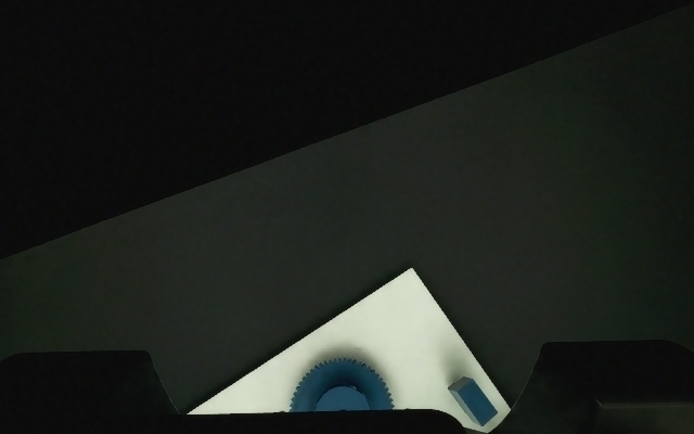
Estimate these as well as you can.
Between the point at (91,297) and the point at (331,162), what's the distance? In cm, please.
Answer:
Close to 19.1 cm.
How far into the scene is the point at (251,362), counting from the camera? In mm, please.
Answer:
Close to 237 mm.
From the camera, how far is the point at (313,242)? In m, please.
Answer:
Roughly 0.265 m from the viewpoint.
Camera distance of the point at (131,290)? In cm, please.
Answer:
25.0 cm or so.
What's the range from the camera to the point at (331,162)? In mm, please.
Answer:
Close to 287 mm.
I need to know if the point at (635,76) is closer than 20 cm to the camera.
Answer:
no
